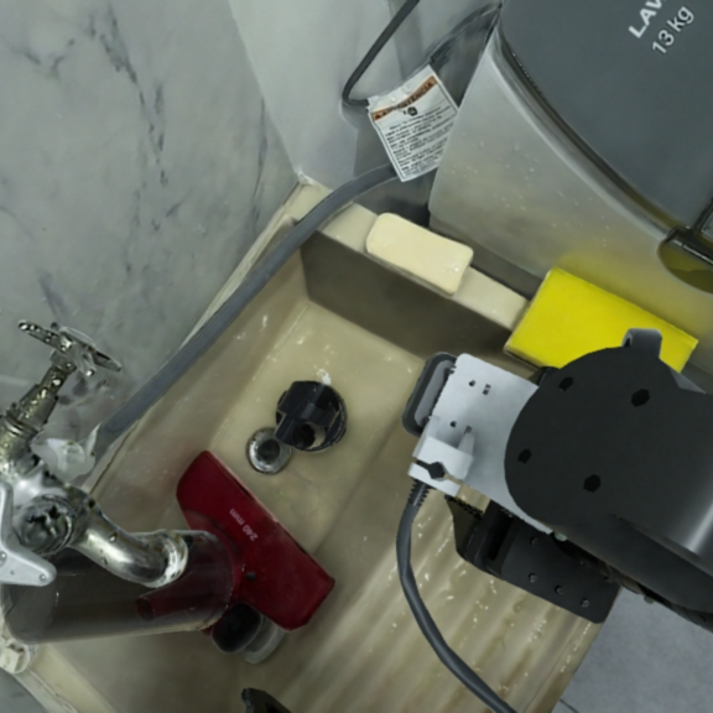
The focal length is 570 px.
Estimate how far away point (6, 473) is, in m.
0.257
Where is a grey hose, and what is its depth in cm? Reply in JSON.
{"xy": [194, 349], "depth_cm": 44.2}
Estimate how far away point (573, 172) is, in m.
0.366
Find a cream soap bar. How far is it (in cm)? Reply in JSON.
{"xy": [428, 251], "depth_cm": 48.1}
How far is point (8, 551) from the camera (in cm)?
20.0
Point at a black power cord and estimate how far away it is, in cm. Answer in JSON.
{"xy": [359, 69], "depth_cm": 48.2}
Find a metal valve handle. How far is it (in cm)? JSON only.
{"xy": [73, 344], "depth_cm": 25.8}
